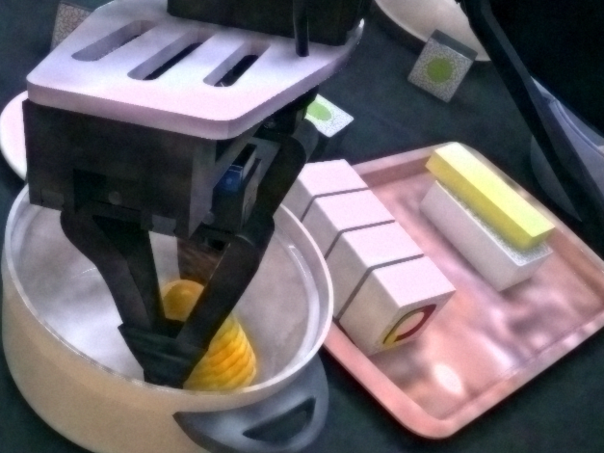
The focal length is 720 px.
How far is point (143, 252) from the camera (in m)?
0.202
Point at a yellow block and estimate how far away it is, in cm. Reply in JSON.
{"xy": [502, 213], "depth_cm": 38.5}
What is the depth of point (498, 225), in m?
0.388
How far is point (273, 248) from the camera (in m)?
0.286
